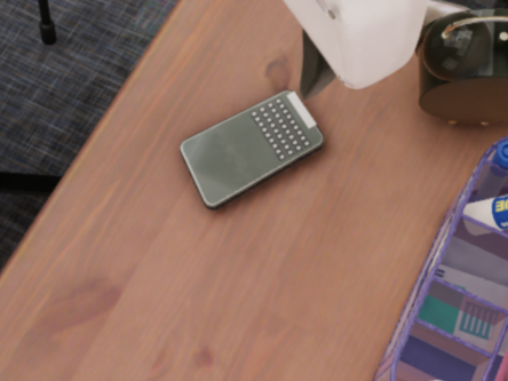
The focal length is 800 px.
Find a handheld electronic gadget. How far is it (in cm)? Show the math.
Pixel: (283, 144)
Edge pixels: (192, 178), (312, 118)
Size in pixels = √((312 − 192)² + (178 − 118)²) = 134 px
True size ≈ 10.3 cm
Depth = focal length × true size ÷ size in pixels = 800 × 10.3 ÷ 134 = 61.5 cm
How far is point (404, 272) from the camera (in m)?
0.58
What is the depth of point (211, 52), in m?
0.65
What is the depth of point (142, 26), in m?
1.51
